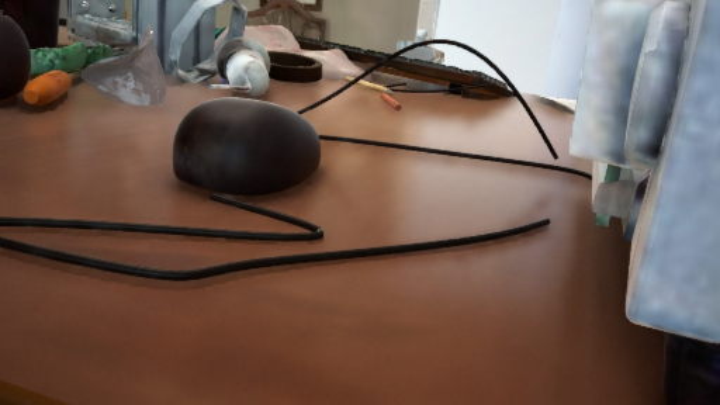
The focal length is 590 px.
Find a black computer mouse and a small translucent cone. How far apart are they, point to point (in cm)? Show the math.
Black computer mouse: at (290, 148), depth ≈ 24.9 cm
Small translucent cone: at (121, 75), depth ≈ 42.0 cm
Gap across the image ≈ 15.6 cm
Depth gap = 42.0 - 24.9 = 17.1 cm
Total distance = √(gap across the image² + depth gap²) = √(15.6² + 17.1²) = 23.1 cm
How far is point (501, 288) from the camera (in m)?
0.178
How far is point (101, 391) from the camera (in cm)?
11.0
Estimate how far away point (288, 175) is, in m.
0.251
